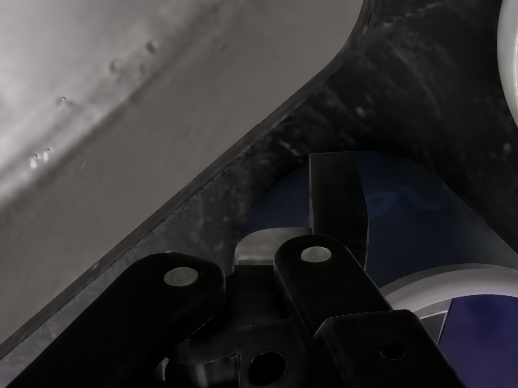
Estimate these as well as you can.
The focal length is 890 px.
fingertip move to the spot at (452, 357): Right 0.01m / down 0.07m / forward 0.04m
